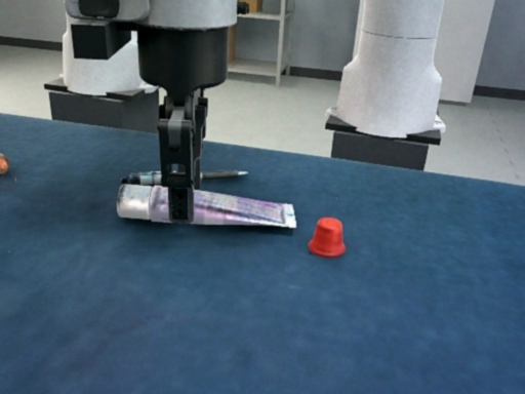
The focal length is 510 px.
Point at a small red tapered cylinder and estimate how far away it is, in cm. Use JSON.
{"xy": [331, 243], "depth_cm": 45.1}
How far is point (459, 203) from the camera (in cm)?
57.1
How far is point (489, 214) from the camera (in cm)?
55.0
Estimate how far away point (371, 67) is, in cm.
74.4
